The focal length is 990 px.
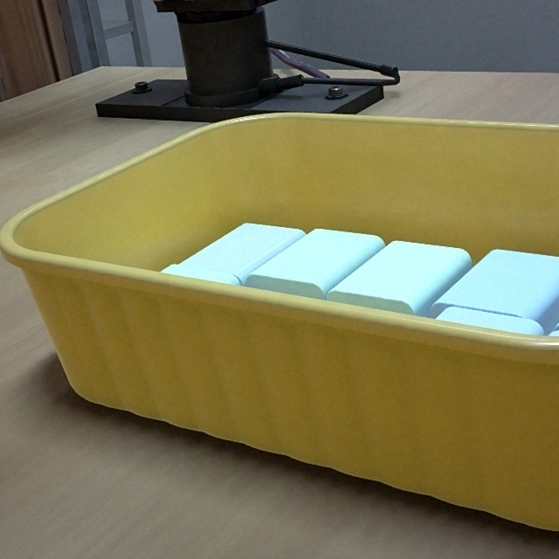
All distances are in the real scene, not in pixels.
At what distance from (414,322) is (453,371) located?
17 millimetres

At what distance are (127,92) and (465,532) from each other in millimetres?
578

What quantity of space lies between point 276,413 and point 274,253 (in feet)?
0.383

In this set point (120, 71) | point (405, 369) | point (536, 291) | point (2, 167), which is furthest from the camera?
point (120, 71)

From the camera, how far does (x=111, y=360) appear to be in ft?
1.077

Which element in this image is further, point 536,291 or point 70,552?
point 536,291

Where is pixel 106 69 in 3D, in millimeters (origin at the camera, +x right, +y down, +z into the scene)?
(-161, -196, 929)

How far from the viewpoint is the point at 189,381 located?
31.0 centimetres

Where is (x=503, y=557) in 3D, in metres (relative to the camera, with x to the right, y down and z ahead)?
(0.058, 0.072, 0.256)

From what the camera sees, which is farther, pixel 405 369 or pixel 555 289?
pixel 555 289

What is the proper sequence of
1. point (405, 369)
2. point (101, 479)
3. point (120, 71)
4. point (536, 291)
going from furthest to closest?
point (120, 71) > point (536, 291) > point (101, 479) > point (405, 369)

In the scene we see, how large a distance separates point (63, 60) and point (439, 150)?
0.648m

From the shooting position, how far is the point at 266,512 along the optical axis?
0.285 m

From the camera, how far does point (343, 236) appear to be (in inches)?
15.85

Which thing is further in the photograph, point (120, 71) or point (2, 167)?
point (120, 71)

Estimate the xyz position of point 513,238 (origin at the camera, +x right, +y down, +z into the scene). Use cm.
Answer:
(9.1, -1.6, 38.9)

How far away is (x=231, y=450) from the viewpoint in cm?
31.7

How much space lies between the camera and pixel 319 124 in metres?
0.427

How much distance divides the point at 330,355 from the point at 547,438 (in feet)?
0.197

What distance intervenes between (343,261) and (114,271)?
0.112 metres

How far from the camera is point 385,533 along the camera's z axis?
0.270 m

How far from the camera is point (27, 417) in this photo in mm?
353

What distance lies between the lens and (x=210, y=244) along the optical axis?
41.5 cm
